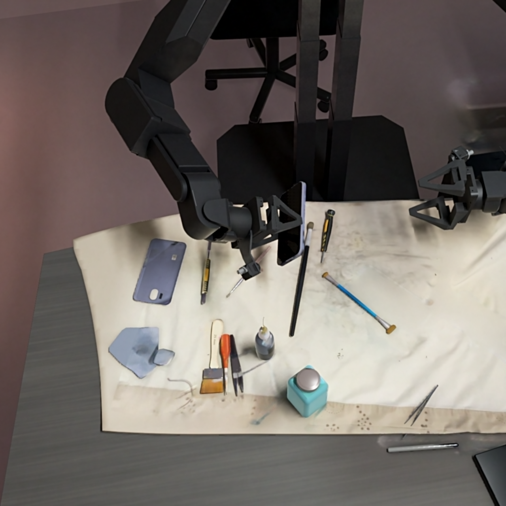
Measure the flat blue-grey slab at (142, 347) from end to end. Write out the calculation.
Actual size ≈ 8.6 cm
Opposite edges: (120, 363), (159, 337)
Size in the image = sqrt((159 - 120)^2 + (363 - 337)^2) = 47 px
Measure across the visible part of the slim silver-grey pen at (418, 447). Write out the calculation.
Actual size ≈ 12.2 cm
Opposite edges: (387, 450), (458, 444)
Size in the image = sqrt((458 - 387)^2 + (450 - 444)^2) = 71 px
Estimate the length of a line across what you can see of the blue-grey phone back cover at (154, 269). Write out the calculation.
Actual size ≈ 7.8 cm
Opposite edges: (142, 266), (178, 276)
Size in the image = sqrt((178 - 142)^2 + (276 - 266)^2) = 37 px
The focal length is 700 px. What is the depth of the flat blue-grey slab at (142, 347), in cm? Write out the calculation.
Distance from the camera = focal length * actual size / size in the image = 700 * 8.6 / 47 = 128.1 cm
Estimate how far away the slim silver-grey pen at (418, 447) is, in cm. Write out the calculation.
Distance from the camera = focal length * actual size / size in the image = 700 * 12.2 / 71 = 120.3 cm
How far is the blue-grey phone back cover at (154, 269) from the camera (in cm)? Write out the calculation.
Distance from the camera = focal length * actual size / size in the image = 700 * 7.8 / 37 = 147.6 cm
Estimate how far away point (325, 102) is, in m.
2.62
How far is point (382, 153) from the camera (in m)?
2.21
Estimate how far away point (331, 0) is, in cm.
228.3
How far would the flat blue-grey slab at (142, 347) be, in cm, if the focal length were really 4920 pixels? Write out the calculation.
Distance from the camera = focal length * actual size / size in the image = 4920 * 8.6 / 47 = 900.3 cm
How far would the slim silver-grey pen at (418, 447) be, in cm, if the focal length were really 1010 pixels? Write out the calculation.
Distance from the camera = focal length * actual size / size in the image = 1010 * 12.2 / 71 = 173.5 cm
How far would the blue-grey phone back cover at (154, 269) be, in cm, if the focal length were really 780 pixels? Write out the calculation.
Distance from the camera = focal length * actual size / size in the image = 780 * 7.8 / 37 = 164.4 cm
